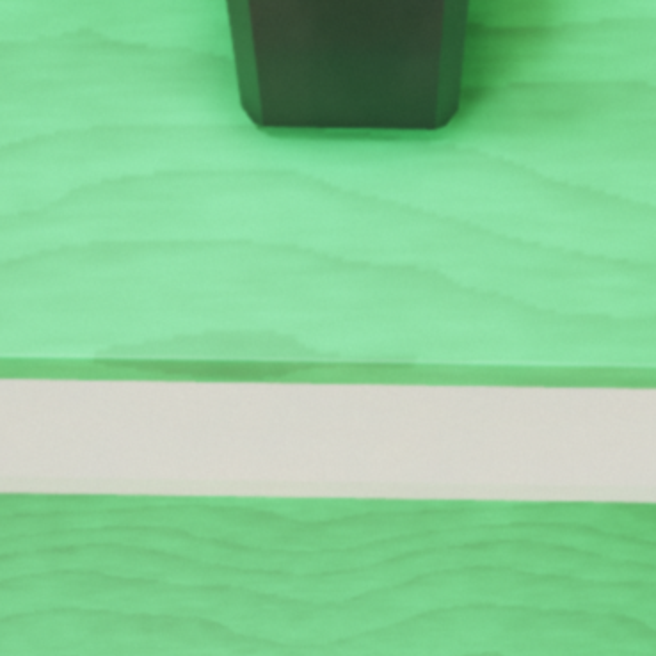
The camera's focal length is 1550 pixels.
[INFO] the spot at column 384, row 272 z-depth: 9.7 cm
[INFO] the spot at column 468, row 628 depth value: 23.5 cm
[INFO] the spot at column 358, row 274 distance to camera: 9.7 cm
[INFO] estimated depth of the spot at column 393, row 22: 9.0 cm
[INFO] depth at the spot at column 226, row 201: 10.0 cm
